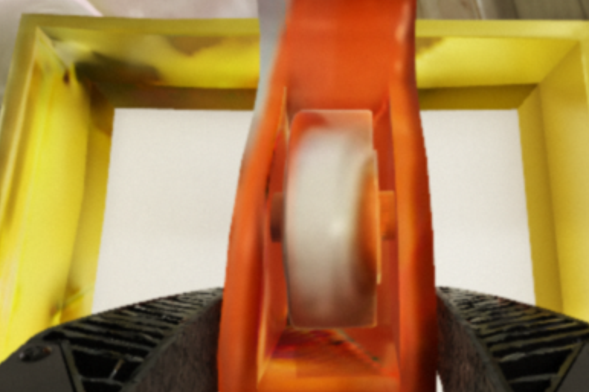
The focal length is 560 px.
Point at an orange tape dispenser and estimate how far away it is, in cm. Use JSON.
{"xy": [292, 267], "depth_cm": 11.5}
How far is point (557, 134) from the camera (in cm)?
27.9
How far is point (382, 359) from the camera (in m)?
0.132
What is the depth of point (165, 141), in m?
0.296
